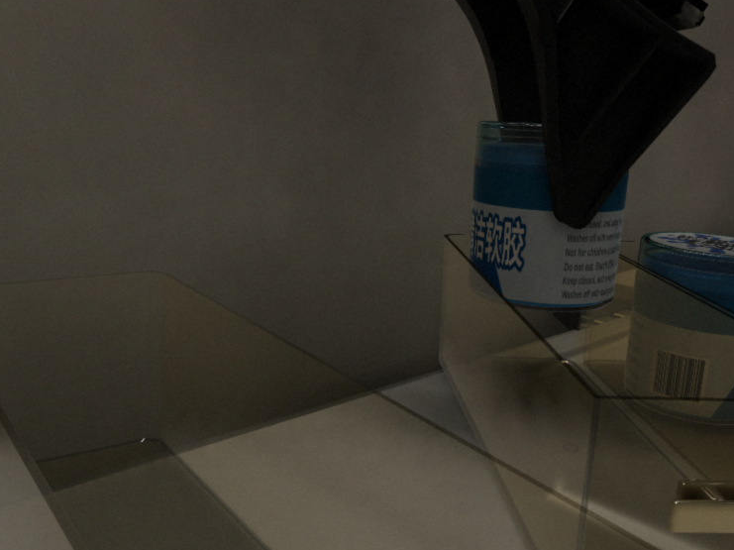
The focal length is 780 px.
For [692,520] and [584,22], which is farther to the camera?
[584,22]

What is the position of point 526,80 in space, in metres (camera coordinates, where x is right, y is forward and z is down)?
(0.074, 0.365, -0.091)

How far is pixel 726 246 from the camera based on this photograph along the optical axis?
1.160 ft

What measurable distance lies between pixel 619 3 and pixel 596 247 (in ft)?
0.313

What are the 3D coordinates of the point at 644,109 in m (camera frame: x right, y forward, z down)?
(0.107, 0.302, -0.064)

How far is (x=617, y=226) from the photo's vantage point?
0.327 meters

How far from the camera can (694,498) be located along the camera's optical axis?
193 mm

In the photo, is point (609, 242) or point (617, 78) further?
point (609, 242)

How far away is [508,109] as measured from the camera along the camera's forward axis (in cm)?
36.6

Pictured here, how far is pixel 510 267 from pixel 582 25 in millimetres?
98

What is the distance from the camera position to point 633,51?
29.2 centimetres

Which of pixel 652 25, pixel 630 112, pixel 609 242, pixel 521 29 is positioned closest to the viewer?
pixel 652 25

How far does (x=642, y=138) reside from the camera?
30.0 cm

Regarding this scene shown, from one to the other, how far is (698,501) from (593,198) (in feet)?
0.497

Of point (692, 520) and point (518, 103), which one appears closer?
point (692, 520)

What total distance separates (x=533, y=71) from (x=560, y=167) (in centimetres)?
8.0

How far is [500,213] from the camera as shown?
0.324 meters

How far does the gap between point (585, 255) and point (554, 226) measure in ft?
0.061

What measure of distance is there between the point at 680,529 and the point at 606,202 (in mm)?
162

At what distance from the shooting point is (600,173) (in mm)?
308

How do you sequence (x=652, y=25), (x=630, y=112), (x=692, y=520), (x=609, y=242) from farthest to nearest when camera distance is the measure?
(x=609, y=242) → (x=630, y=112) → (x=652, y=25) → (x=692, y=520)

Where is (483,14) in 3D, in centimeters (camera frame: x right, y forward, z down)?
(5.4, 35.9, -12.0)

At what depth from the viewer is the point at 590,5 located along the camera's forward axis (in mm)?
292
